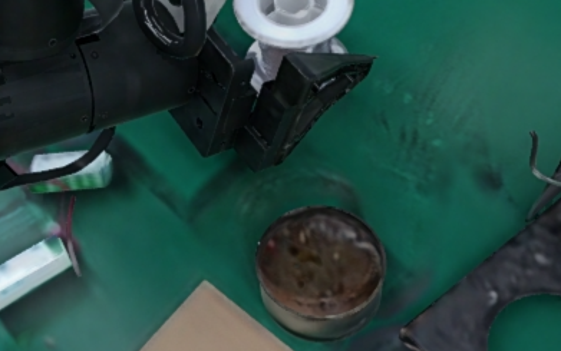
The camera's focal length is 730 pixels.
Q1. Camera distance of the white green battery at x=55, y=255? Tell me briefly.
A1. Approximately 38.2 cm.

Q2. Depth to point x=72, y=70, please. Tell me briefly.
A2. Roughly 30.9 cm from the viewpoint.

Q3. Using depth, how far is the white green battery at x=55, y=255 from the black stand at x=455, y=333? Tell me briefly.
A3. Around 20.7 cm.

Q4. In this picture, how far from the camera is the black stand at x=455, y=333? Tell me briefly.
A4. 36.6 cm.

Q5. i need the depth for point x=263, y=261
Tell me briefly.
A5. Point x=263, y=261 sits about 38.1 cm away.

